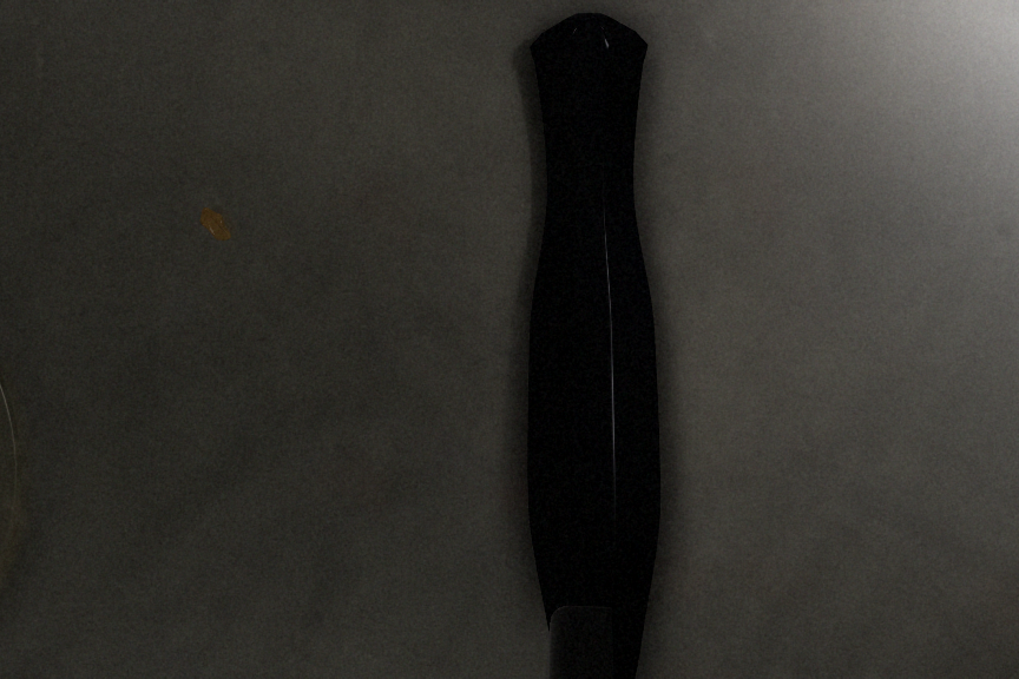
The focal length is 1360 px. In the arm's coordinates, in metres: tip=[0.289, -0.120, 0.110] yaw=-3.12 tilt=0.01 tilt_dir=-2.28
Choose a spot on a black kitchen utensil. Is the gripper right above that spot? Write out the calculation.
Black kitchen utensil: pixel (582, 85)
Spot straight below the gripper: (732, 449)
Gap right in the picture ≈ -0.031 m
Gap up in the picture ≈ 0.072 m
Picture right, in the arm's axes = (cos(yaw), sin(yaw)) = (cos(-3.12), sin(-3.12)) = (-1.000, -0.022)
Picture up, in the arm's axes = (-sin(yaw), cos(yaw)) = (0.022, -1.000)
Move = gap right × picture right + gap up × picture up = -0.031 × (-1.000, -0.022) + 0.072 × (0.022, -1.000) = (0.033, -0.071) m
Goal = tip + move = (0.289, -0.120) + (0.033, -0.071) = (0.322, -0.191) m
Distance to move = √(0.033² + (-0.071)²) = 0.078 m
Lined up (within 0.02 m)? 0.078 ≥ 0.02, so no
